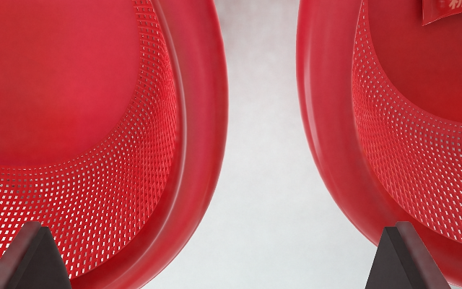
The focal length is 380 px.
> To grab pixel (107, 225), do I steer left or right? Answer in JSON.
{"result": "left"}
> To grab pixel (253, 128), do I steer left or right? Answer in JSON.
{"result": "right"}
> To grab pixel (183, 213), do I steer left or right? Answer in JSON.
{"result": "left"}
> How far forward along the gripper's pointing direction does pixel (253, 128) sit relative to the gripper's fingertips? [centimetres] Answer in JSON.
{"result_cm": 19.9}
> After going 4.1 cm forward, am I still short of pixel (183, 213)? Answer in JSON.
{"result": true}
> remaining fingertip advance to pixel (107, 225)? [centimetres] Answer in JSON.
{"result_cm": 11.6}
